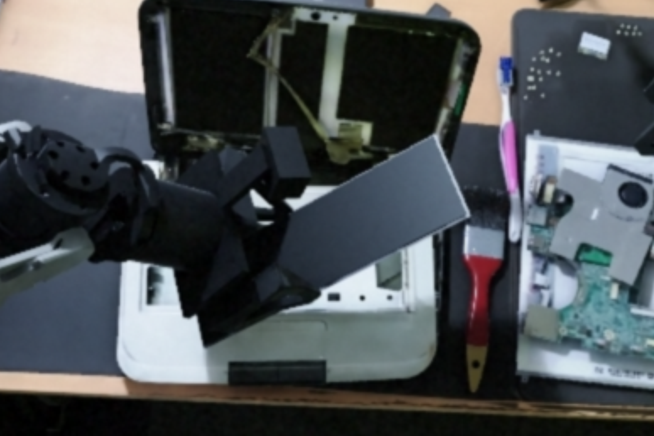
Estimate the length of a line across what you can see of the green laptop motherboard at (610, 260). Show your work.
Physical span ≈ 18.5 cm
Edges: (608, 353), (614, 165)
Span in pixels = √((614 - 608)² + (353 - 165)²) = 188 px
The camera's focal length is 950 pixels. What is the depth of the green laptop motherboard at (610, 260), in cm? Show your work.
Depth = focal length × physical span / span in pixels = 950 × 18.5 / 188 = 93.5 cm
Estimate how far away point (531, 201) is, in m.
0.90
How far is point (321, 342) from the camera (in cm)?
81.1
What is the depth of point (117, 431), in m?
1.46
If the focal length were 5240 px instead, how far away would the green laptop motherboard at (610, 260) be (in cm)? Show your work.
Depth = focal length × physical span / span in pixels = 5240 × 18.5 / 188 = 515.6 cm
